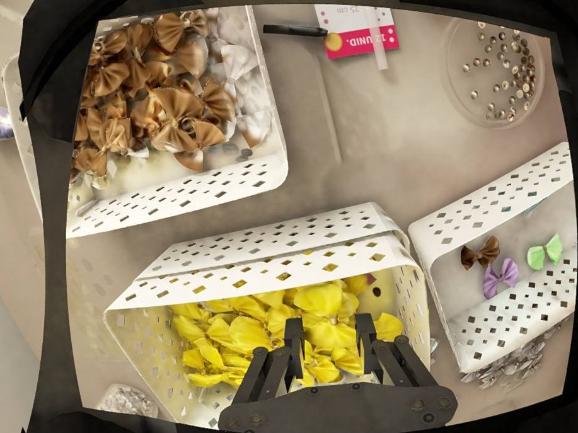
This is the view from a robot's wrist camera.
### Current distance from fingertips to the white basket at <232, 241>? Tell me briefly.
Roughly 0.091 metres.

### Gripper needs to face the small round beads at <524, 43>. What's the shift across and up/down? Tell me briefly.
0.159 metres right and 0.171 metres up, roughly.

### How much further along its pointing direction must the tool tip go to reach the level of the small round beads at <524, 43>? Tell me briefly.
About 0.081 metres.

